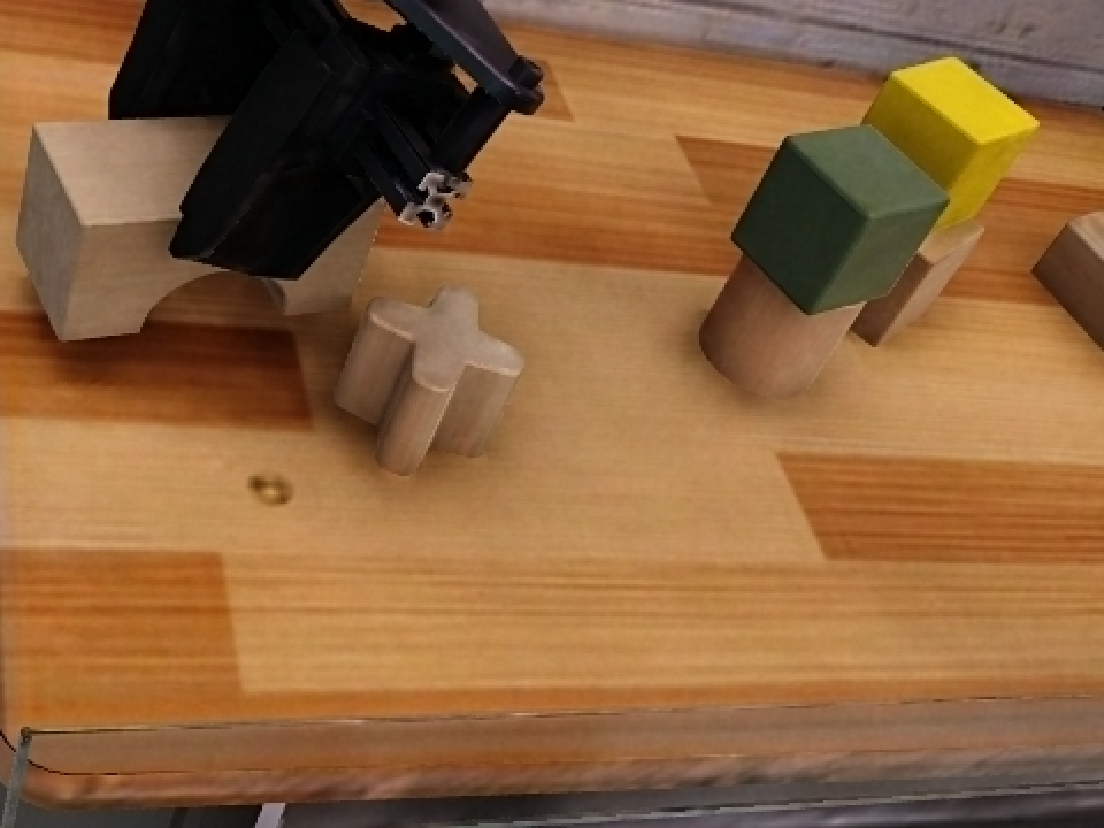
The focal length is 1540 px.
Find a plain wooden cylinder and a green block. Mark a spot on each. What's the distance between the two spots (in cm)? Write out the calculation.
Plain wooden cylinder: at (744, 350), depth: about 34.3 cm
Green block: at (801, 224), depth: about 31.9 cm
Gap in the image plane: about 2.6 cm
Depth gap = 34.3 - 31.9 = 2.4 cm
Straight-line distance = sqrt(gap in the image plane^2 + depth gap^2) = sqrt(2.6^2 + 2.4^2) = 3.5 cm
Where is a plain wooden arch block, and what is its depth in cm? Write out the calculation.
Pixel: (109, 240)
Opposite edges: (124, 119), (124, 333)
Apparent size = 333 - 119 = 214 px
Actual size: about 3.9 cm
Distance from the camera = focal length * actual size / apparent size = 1540 * 3.9 / 214 = 28.1 cm
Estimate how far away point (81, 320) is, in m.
0.28
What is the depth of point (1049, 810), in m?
0.36
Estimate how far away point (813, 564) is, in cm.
31.3
